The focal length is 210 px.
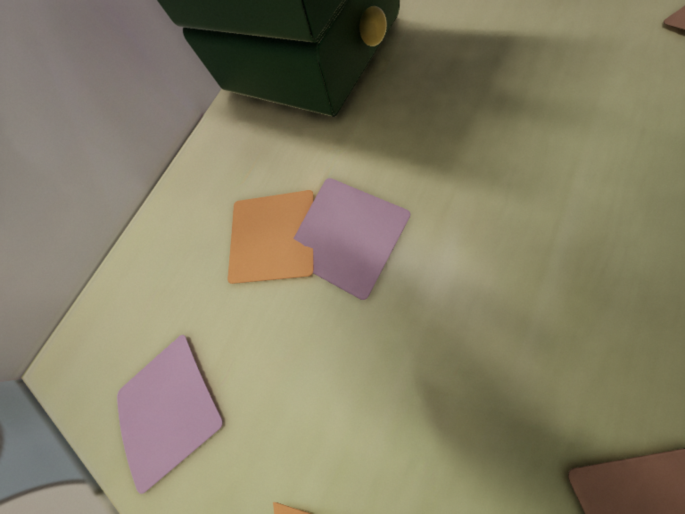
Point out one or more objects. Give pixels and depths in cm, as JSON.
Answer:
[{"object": "orange card", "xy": [284, 257], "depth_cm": 22.3}, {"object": "purple card", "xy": [176, 417], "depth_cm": 19.8}]

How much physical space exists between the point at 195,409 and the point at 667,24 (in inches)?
22.59

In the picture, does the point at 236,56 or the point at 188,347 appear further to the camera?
the point at 236,56

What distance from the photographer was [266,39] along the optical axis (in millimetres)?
212

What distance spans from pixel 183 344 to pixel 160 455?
0.093 m

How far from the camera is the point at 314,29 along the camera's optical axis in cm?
18.4

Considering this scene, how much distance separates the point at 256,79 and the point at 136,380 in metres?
0.363

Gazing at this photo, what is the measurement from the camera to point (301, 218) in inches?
9.13

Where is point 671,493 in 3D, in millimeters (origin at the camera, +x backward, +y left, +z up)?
(-124, -191, -138)

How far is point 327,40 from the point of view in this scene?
0.203 m

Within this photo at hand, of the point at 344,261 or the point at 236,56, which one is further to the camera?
the point at 236,56

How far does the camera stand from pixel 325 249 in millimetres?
215

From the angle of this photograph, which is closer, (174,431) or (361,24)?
(174,431)

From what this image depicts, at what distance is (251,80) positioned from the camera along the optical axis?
267 millimetres

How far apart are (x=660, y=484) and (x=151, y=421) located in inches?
14.82

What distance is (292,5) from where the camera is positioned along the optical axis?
6.64 inches

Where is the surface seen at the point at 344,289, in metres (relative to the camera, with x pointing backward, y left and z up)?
(-0.200, -0.002, -0.031)

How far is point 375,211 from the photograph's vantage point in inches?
8.45
